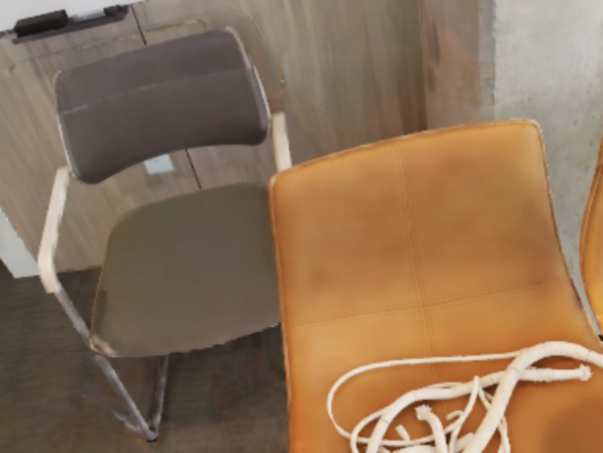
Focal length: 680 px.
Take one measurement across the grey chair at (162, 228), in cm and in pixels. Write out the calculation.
True size ~ 101.7 cm
Endpoints: (148, 443), (176, 37)
Size in pixels = sqrt((176 - 148)**2 + (443 - 37)**2) = 407 px
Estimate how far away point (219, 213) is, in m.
1.689
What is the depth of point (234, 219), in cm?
166.0
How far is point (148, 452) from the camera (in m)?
1.818
